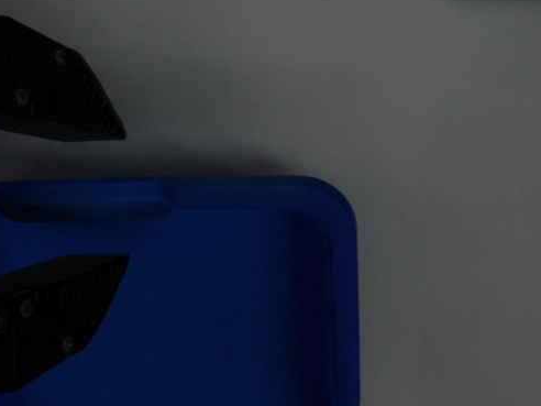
Input: What's the distance from my viewpoint to the spot at pixel (x=221, y=214)?
a: 11 centimetres
b: 18 centimetres
c: 29 centimetres
Output: c: 29 centimetres
Input: What's the distance from my viewpoint to the spot at pixel (x=266, y=394)?
a: 33 centimetres
b: 60 centimetres
Output: a: 33 centimetres
Input: What's the distance from my viewpoint to the spot at pixel (x=515, y=350)?
a: 31 centimetres
b: 58 centimetres
Output: a: 31 centimetres
Input: What's the distance from my viewpoint to the spot at pixel (x=529, y=14)?
a: 71 centimetres
b: 24 centimetres
c: 35 centimetres
d: 50 centimetres
Output: b: 24 centimetres
Input: What's the distance from my viewpoint to the spot at pixel (x=389, y=399)?
a: 6 centimetres
b: 11 centimetres
c: 19 centimetres
d: 32 centimetres
Output: d: 32 centimetres
Input: What's the distance from my viewpoint to the spot at pixel (x=267, y=199)?
a: 71 centimetres
b: 134 centimetres
c: 38 centimetres
d: 20 centimetres
Output: d: 20 centimetres
